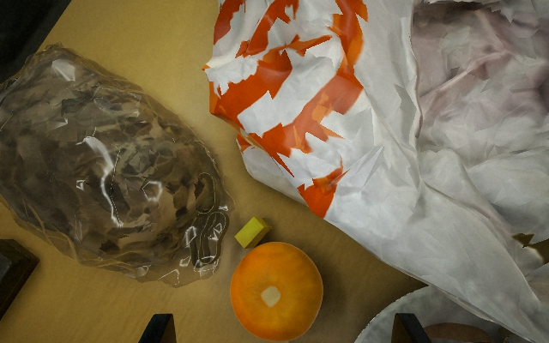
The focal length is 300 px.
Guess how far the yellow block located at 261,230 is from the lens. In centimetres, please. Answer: approximately 26.6 cm
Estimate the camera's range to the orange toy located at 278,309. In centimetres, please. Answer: approximately 21.9 cm
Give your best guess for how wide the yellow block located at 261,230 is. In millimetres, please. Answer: approximately 32 mm
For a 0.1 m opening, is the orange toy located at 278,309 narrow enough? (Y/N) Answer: Y
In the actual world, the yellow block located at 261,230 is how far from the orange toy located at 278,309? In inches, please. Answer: approximately 2.7 in
